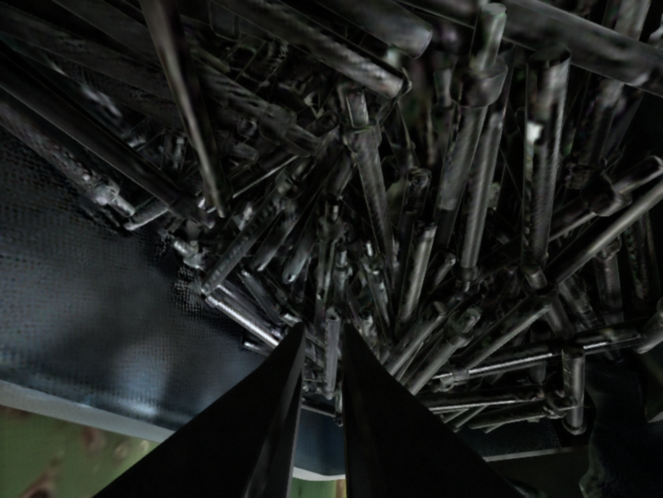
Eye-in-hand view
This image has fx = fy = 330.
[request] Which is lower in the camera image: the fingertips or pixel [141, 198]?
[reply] The fingertips.
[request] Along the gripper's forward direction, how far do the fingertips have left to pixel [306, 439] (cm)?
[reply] 3.3 cm.
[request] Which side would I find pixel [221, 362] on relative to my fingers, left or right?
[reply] Left.
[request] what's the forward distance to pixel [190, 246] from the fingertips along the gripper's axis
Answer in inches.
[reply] 1.0 in.
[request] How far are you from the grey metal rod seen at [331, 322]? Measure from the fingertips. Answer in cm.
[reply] 1.0 cm.
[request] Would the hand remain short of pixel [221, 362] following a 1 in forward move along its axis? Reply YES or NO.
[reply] NO.
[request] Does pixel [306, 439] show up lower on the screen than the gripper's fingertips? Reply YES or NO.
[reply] YES.
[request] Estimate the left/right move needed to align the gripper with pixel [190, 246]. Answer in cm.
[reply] 5.2 cm left.
